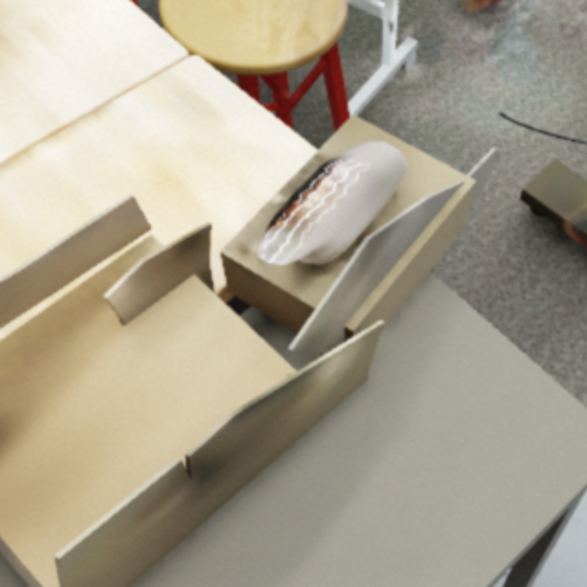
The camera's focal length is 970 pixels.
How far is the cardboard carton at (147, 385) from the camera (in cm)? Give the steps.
Actual size ≈ 25.1 cm
Endpoints: (67, 292), (238, 492)
Size in the image = √((238 − 67)² + (492 − 292)²) = 263 px
Depth = focal length × actual size / size in the image = 970 × 25.1 / 263 = 92.6 cm
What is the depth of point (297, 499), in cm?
89.7
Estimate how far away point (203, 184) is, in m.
1.084
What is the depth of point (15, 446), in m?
0.836
